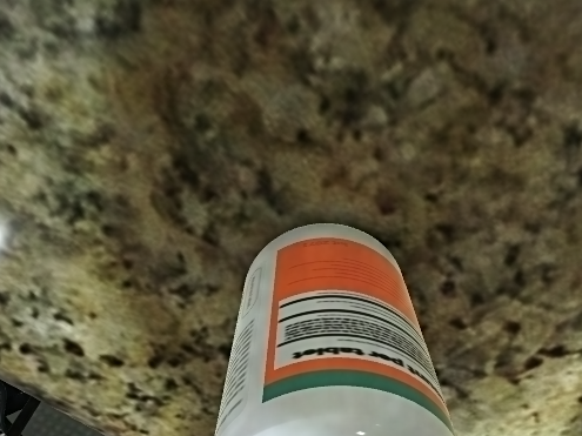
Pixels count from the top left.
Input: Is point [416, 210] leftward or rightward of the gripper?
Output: Right.
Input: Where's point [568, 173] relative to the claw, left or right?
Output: Right.
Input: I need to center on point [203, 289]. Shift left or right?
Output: Left.
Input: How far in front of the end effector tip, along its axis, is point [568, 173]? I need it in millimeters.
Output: 68 mm.
